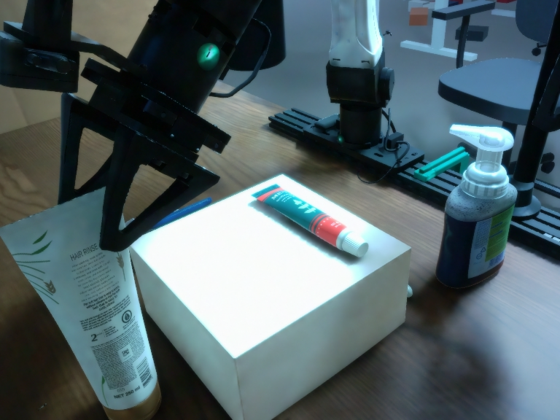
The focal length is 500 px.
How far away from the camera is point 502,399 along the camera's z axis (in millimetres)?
417

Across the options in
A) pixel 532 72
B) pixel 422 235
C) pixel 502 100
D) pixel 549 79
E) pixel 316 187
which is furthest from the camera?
pixel 532 72

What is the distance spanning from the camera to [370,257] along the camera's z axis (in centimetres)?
43.7

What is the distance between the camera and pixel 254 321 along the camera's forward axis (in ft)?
1.253

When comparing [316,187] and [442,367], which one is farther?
[316,187]

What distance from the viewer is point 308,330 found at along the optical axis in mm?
396

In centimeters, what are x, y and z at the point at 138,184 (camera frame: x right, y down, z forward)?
(-21.5, -3.8, 76.6)

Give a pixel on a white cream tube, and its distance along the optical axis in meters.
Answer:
[63,246], 0.330 meters

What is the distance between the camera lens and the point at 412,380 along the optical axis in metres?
0.439

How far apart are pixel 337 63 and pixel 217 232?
1.038 ft

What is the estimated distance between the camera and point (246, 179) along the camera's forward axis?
0.760 meters

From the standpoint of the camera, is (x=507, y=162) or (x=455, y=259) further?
(x=507, y=162)

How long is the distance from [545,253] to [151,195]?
1.713ft

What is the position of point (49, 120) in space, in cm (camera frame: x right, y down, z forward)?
(-46.5, -18.0, 101.5)

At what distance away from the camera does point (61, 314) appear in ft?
1.136

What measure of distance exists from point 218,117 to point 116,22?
303 mm

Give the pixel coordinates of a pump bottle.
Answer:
(488, 223)

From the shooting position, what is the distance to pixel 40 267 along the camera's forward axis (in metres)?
0.326

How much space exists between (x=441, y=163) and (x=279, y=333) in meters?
0.423
